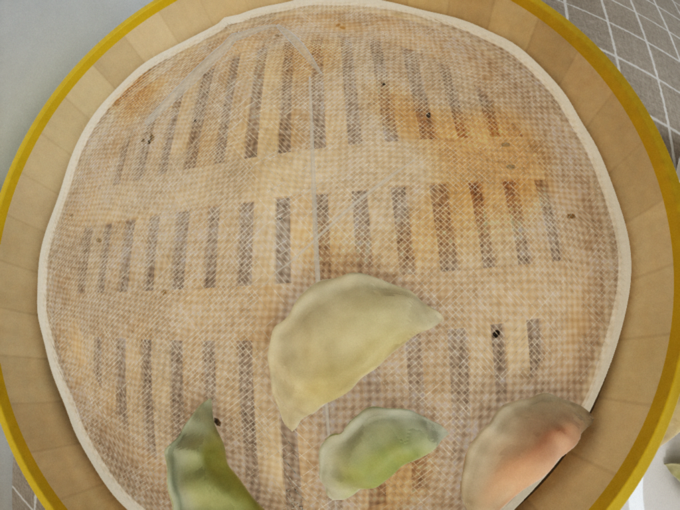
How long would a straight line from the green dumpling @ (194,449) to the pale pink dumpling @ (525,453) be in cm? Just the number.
9.2
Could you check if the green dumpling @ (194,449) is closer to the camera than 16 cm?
yes
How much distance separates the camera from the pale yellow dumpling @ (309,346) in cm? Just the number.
8.6
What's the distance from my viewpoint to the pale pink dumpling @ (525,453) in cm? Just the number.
7.3
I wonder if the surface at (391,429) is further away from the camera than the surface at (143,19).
no
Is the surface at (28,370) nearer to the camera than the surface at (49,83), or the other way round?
surface at (28,370)
